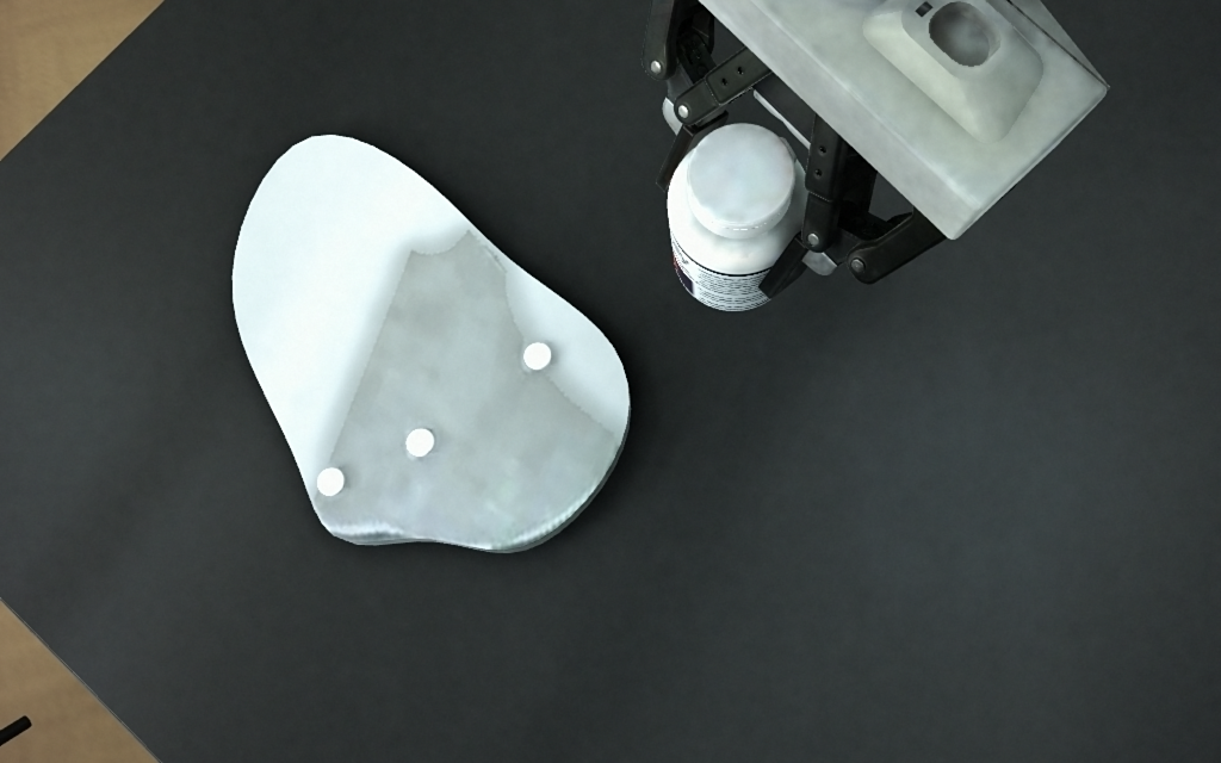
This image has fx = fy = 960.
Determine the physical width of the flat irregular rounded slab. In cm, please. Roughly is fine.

15

